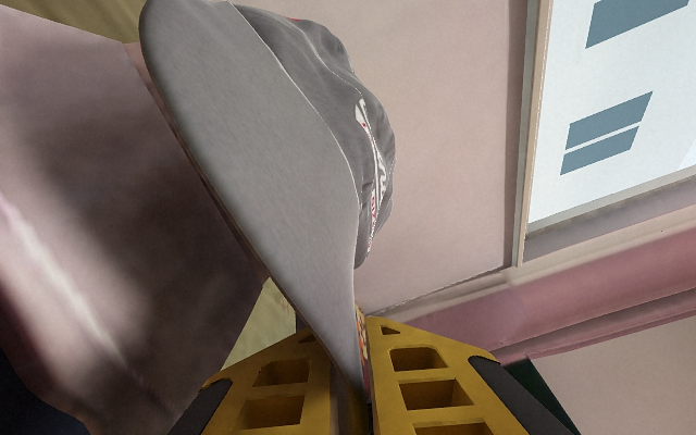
### Could you estimate how far point (253,367) is from the camera?
[A] 0.13 m [B] 0.09 m [C] 0.06 m [D] 0.04 m
C

### What distance separates the grey baseball cap at pixel (313,149) from the camera?
[A] 0.17 m [B] 0.09 m
B

### Work out how far point (26,60) is from the camera's viewpoint.
[A] 0.02 m [B] 0.04 m [C] 0.08 m [D] 0.03 m
C

### Which lies at the greater depth: point (215,16) or point (476,79)?
[A] point (215,16) [B] point (476,79)
B

